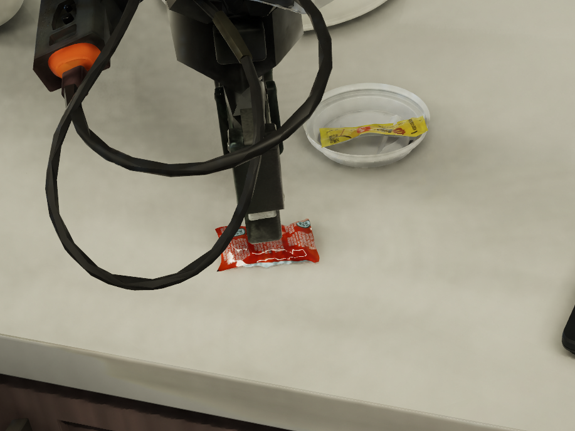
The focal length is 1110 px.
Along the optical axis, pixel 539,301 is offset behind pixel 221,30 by 12 centimeters.
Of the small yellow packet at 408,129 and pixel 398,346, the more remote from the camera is the small yellow packet at 408,129.
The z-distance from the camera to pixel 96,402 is 74 centimeters.
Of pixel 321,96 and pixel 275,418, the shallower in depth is pixel 321,96.
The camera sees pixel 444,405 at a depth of 62 centimeters.
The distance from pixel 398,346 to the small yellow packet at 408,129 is 19 centimeters.
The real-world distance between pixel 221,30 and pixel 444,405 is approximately 24 centimeters.
